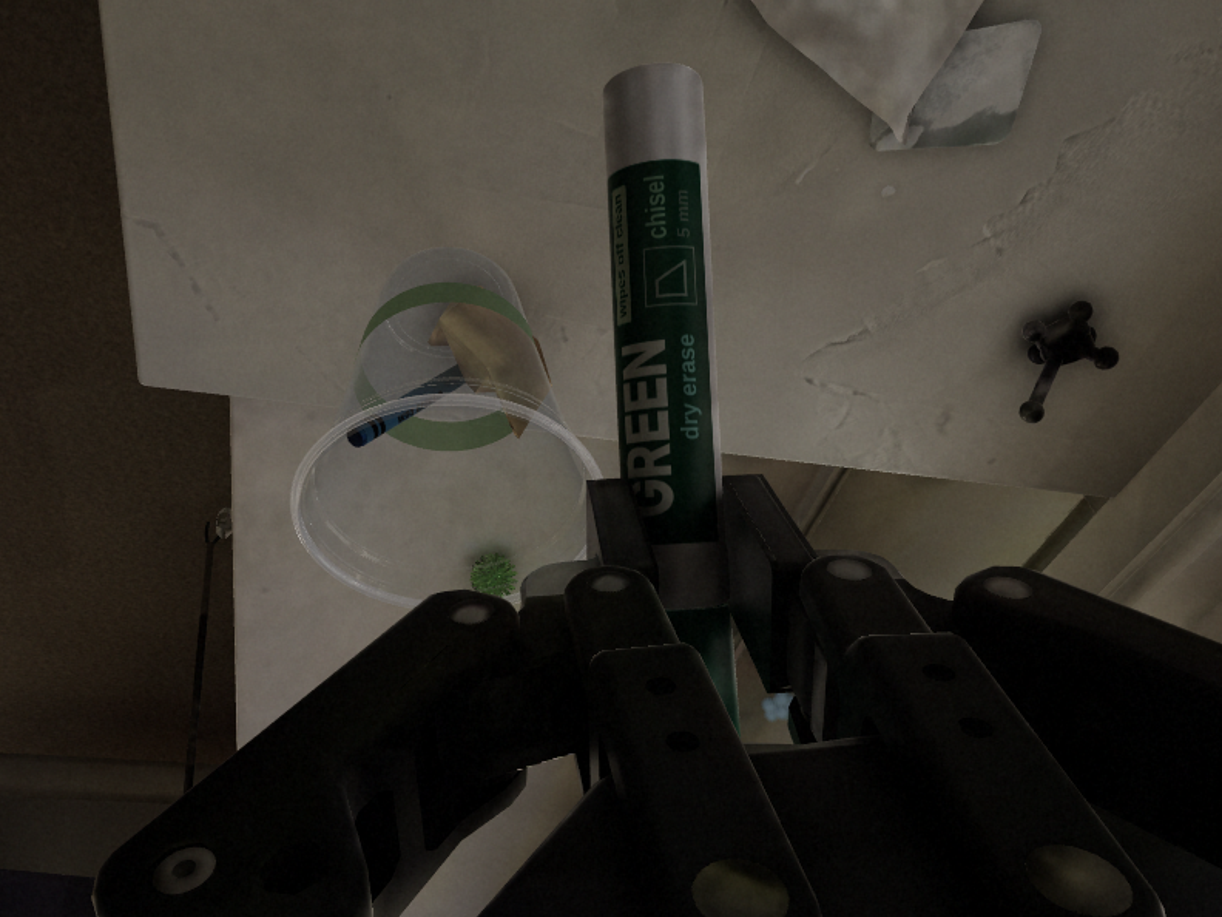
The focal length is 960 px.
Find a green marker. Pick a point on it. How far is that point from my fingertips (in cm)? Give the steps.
Where the fingertips would meet: at (668, 532), depth ≈ 17.2 cm
Green marker: at (645, 176), depth ≈ 16.0 cm
Forward = object depth − fingertip depth = 16.0 − 17.2 = -1.2 cm
Right of the fingertips ≈ -0.6 cm
Down from the fingertips ≈ -6.0 cm
Distance = √(forward² + right² + down²) = √((-1.2)² + (-0.6)² + (-6.0)²) = 6.1 cm
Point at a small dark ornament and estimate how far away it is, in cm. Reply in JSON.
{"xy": [1076, 334], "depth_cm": 37.2}
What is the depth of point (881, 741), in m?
0.099
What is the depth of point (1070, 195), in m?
0.344
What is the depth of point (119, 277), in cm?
158.6
